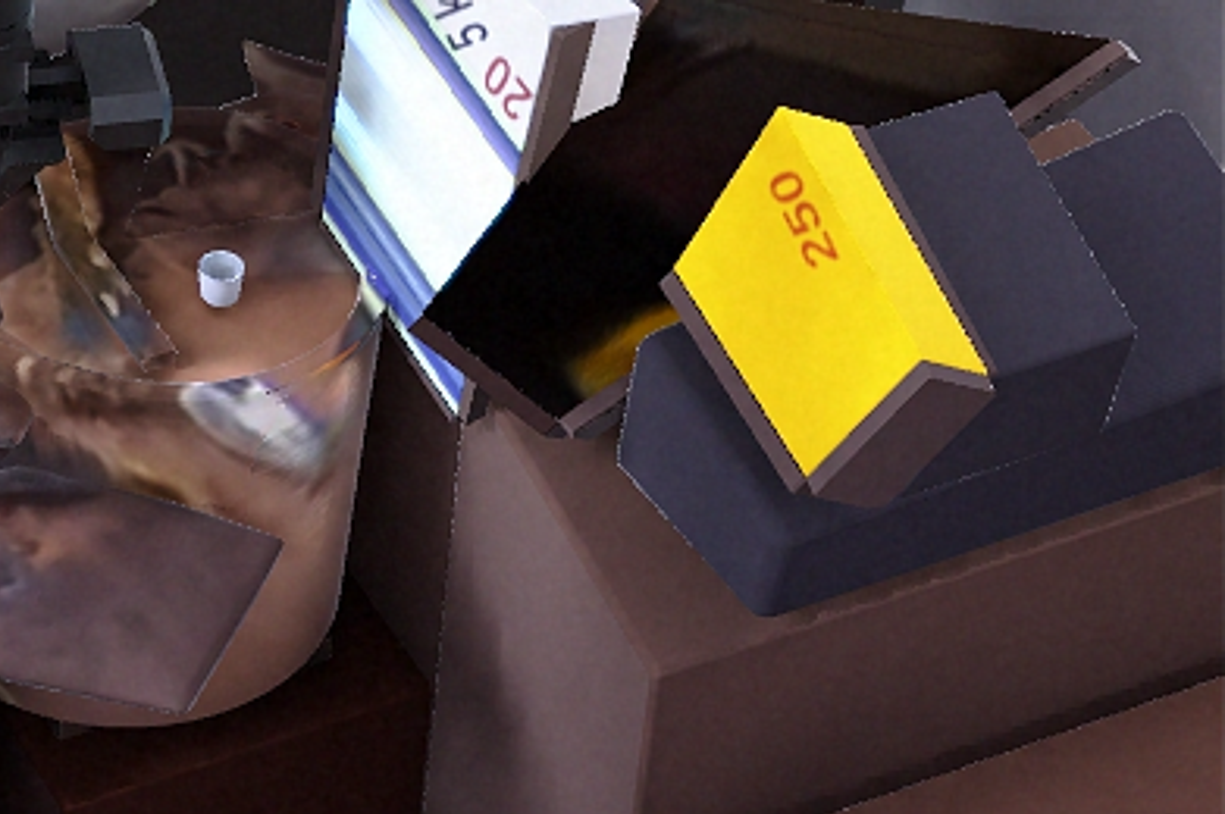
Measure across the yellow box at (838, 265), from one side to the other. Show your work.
Physical span ≈ 10.0 cm
Opposite edges: (717, 335), (904, 228)
Apparent span = √((904 - 717)² + (335 - 228)²) = 215 px
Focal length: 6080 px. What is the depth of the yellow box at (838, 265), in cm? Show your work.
Distance = focal length · physical span / apparent span = 6080 · 10.0 / 215 = 282.8 cm
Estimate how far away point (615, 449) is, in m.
2.86
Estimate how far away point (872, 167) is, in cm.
276.5
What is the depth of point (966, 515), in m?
2.80
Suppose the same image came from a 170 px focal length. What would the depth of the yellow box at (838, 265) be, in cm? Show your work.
Distance = focal length · physical span / apparent span = 170 · 10.0 / 215 = 7.9 cm
